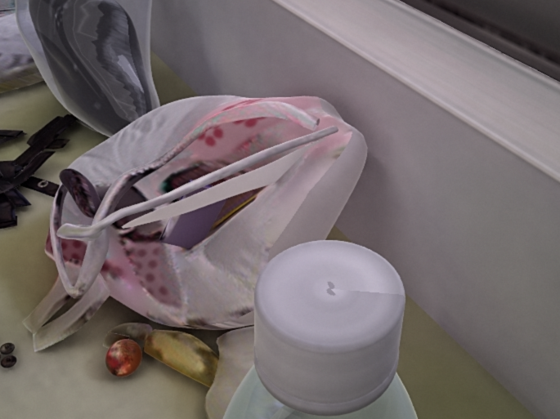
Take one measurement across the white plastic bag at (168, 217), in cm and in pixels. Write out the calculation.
Actual size ≈ 16.3 cm
Edge pixels: (48, 232), (349, 197)
Apparent size = √((349 − 48)² + (232 − 197)²) = 303 px
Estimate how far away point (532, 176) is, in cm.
30.8
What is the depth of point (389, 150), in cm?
40.1
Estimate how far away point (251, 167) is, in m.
0.418
